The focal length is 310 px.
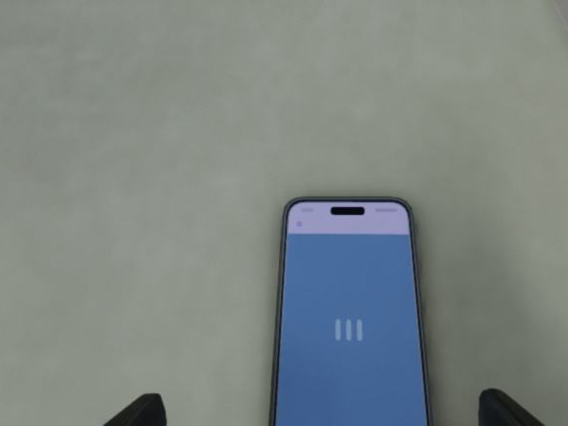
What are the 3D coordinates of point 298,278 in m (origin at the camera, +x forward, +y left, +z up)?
(0.167, -0.008, -0.036)

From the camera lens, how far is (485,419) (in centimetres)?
8.1

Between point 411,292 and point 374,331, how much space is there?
2.8cm

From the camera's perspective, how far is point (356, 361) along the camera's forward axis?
5.83 inches

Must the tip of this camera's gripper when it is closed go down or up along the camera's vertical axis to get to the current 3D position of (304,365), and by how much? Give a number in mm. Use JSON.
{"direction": "down", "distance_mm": 19}

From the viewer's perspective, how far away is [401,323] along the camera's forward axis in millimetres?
151

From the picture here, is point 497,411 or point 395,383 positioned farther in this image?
point 395,383

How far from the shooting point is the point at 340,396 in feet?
0.472

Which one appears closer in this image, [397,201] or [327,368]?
[327,368]

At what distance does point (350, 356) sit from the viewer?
5.87 inches

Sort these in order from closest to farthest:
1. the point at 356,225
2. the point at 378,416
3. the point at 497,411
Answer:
the point at 497,411 < the point at 378,416 < the point at 356,225

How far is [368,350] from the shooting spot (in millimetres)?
149

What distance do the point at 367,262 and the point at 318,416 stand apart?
0.077 metres

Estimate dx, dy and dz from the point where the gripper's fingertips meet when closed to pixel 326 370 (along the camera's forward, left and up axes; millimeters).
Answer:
(59, -10, -21)

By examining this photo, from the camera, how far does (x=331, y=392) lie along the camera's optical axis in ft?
0.476

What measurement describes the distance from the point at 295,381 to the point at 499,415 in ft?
0.313

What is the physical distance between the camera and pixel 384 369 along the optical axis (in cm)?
14.5

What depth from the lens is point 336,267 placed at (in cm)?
16.6

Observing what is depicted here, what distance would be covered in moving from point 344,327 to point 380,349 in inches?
0.79

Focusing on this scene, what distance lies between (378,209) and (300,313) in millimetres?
72

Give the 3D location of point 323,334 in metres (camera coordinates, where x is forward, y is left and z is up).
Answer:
(0.155, -0.020, -0.062)

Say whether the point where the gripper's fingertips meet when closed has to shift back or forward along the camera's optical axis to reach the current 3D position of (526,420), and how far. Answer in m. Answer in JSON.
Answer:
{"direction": "back", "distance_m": 0.022}

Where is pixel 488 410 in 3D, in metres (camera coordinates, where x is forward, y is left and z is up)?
(0.079, -0.056, -0.055)

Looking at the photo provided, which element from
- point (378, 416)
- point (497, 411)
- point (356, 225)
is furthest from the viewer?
point (356, 225)

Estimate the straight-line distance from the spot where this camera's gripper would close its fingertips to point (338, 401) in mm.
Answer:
65

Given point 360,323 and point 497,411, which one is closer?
point 497,411
